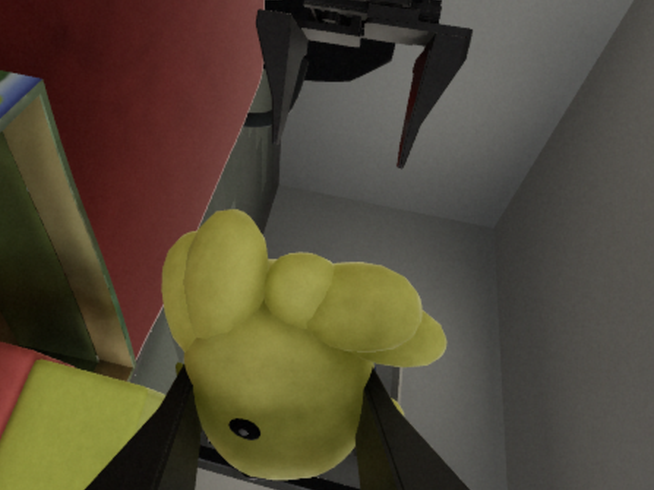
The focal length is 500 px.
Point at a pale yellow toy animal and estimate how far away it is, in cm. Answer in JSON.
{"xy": [249, 313], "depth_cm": 12.7}
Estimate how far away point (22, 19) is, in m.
0.289
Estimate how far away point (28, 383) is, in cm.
24.3
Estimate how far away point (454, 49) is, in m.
0.285
